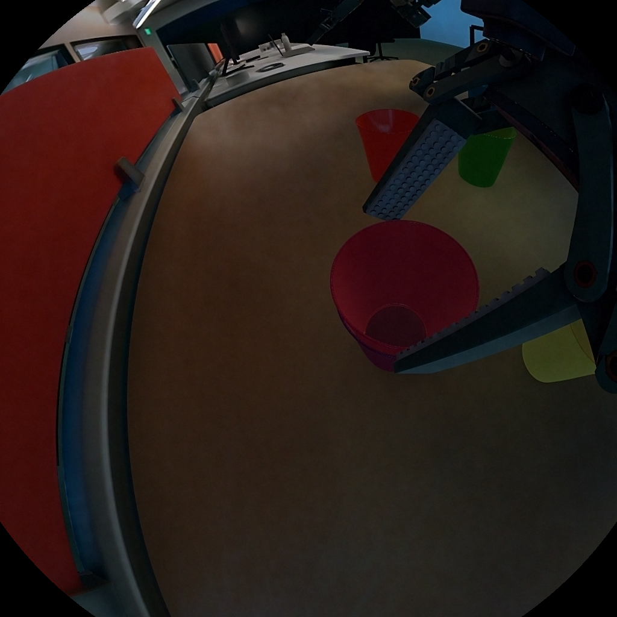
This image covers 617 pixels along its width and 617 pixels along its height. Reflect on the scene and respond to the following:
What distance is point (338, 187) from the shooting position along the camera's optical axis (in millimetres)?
310

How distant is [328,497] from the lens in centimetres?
16.1

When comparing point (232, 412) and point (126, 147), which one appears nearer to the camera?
point (232, 412)

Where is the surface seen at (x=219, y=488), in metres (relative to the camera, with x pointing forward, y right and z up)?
(0.180, -0.079, -0.159)

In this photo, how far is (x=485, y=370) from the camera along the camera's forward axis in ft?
0.569

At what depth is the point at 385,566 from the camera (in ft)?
0.398

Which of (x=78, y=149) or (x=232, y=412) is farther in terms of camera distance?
(x=78, y=149)

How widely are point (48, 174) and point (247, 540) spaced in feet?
1.667

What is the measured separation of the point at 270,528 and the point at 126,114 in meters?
0.808

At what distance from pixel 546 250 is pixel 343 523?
1.108 feet

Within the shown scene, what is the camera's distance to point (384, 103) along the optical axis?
0.425 metres

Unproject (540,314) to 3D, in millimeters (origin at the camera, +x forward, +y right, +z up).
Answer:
(45, 56, -1)

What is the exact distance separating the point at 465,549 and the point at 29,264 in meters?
0.516

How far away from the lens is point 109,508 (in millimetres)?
154

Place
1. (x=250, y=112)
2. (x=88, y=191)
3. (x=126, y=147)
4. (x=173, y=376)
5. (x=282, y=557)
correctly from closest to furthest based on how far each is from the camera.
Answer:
(x=282, y=557), (x=173, y=376), (x=88, y=191), (x=126, y=147), (x=250, y=112)

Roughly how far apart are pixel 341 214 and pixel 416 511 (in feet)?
0.991

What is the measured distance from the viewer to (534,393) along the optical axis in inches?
5.93

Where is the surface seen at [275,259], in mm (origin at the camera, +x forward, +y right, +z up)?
(277, -36, 53)

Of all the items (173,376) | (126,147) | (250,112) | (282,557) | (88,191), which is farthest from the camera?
(250,112)

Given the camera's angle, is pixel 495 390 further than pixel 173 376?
No

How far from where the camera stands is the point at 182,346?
0.841ft

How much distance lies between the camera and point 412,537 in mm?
129
